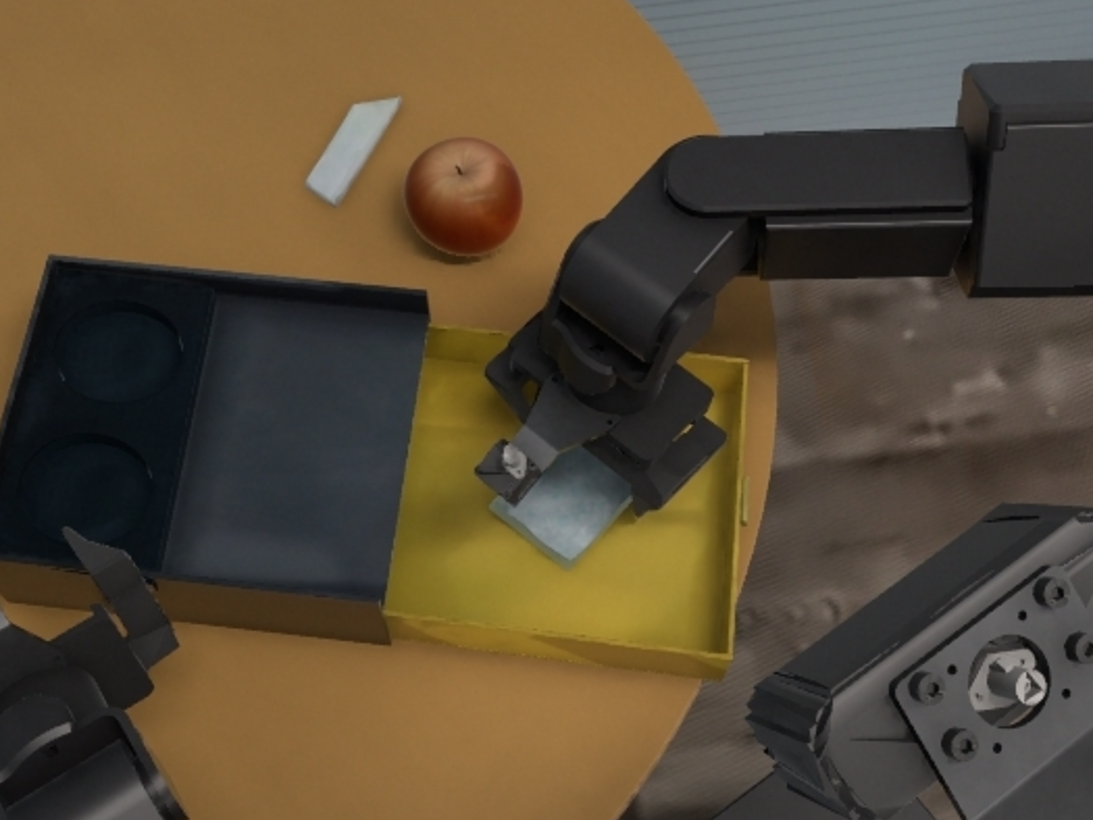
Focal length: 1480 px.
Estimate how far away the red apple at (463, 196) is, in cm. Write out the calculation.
Actual size ≈ 7.8 cm
Edges: (463, 137), (463, 255)
Apparent size = 255 - 137 = 118 px
Distance from the camera = focal length * actual size / apparent size = 1480 * 7.8 / 118 = 97.8 cm
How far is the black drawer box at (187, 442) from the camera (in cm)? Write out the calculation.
Actual size ≈ 24.6 cm
Edges: (0, 421), (405, 468)
Apparent size = sqrt((405 - 0)^2 + (468 - 421)^2) = 408 px
Distance from the camera = focal length * actual size / apparent size = 1480 * 24.6 / 408 = 89.2 cm
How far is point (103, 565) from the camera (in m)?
0.735
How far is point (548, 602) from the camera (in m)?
0.901
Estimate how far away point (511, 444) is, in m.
0.785
